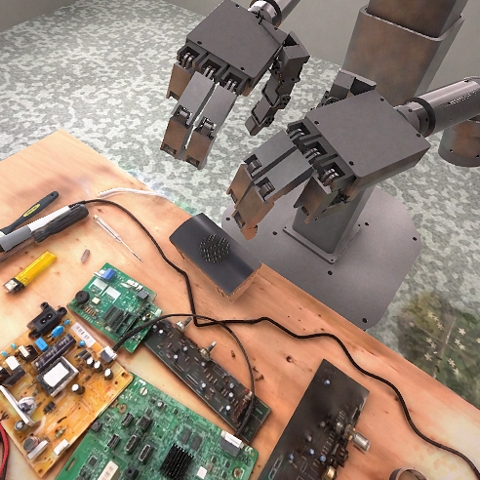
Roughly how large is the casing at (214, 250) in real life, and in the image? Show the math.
True span ≈ 13.6 cm
Endpoints: (184, 222), (247, 281)
Apparent span = √((247 - 184)² + (281 - 222)²) = 86 px
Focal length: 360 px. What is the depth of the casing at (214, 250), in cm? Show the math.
Distance = focal length × true span / apparent span = 360 × 13.6 / 86 = 56.9 cm
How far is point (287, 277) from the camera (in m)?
0.969
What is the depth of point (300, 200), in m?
0.389
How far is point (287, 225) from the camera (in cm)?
106.5
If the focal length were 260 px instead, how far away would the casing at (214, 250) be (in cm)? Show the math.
Distance = focal length × true span / apparent span = 260 × 13.6 / 86 = 41.1 cm
